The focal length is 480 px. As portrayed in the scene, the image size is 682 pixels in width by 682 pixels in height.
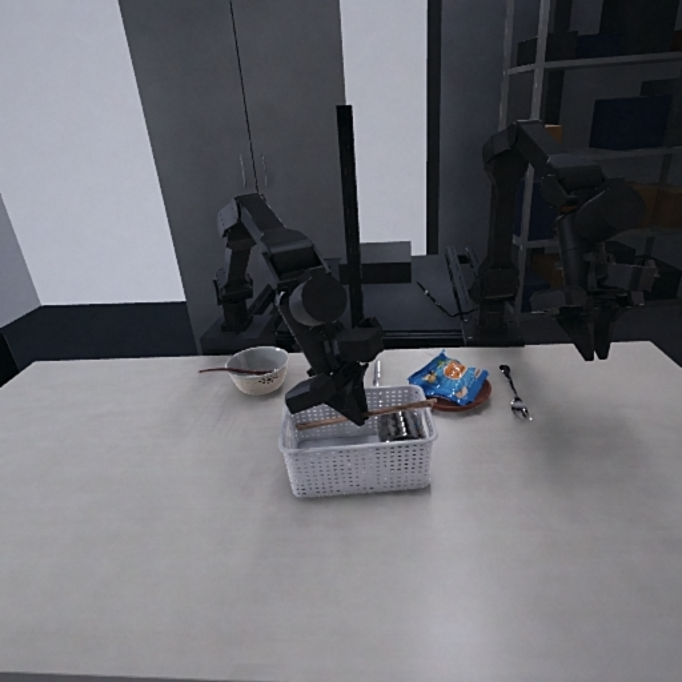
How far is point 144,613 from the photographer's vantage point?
53.9cm

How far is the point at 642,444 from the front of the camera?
733 mm

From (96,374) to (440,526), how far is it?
82.7cm

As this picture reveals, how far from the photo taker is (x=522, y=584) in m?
0.54

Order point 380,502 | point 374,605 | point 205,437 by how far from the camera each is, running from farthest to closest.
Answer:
point 205,437 > point 380,502 > point 374,605

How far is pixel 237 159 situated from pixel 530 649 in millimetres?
2195

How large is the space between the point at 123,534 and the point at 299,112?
1.99 metres

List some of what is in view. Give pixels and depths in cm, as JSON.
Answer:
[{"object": "blue chip bag", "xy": [457, 377], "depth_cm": 85.9}, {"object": "brown plate", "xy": [480, 398], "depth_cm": 85.3}]

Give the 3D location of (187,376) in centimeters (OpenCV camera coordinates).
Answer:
(-33.1, 7.6, 103.6)

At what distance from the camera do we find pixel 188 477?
740 mm

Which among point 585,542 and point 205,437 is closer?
point 585,542

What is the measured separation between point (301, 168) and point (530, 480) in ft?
6.33

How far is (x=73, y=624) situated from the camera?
0.53 meters

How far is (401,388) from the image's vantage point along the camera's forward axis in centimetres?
76.5

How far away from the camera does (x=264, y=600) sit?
543mm

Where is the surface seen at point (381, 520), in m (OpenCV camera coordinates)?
(0.054, 0.237, 0.636)

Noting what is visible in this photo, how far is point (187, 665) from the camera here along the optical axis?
484 mm

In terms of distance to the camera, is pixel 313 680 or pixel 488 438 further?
pixel 488 438
